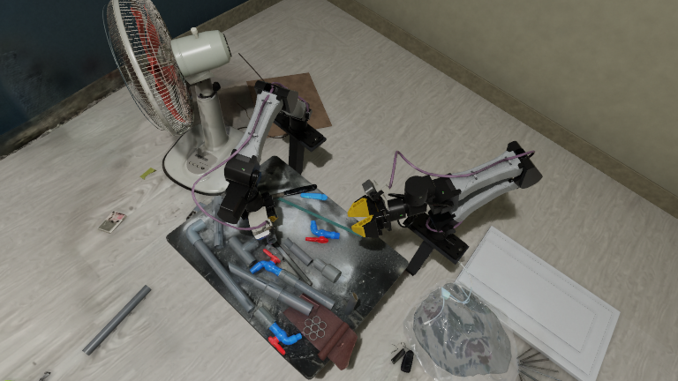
Operator: When you look at this photo, can you tell me which of the two, the standing fan at (196,160) or the thin gray pipe at (95,344), is positioned farther away from the camera that took it?
Robot: The standing fan
Operator: What depth does the camera see the clear plastic bag at (463,340) at? Roughly is fine.
Robot: ~4 ft
Operator: The brown sheet at (332,327) is how far from the camera? Roughly is fine.
Robot: ~4 ft
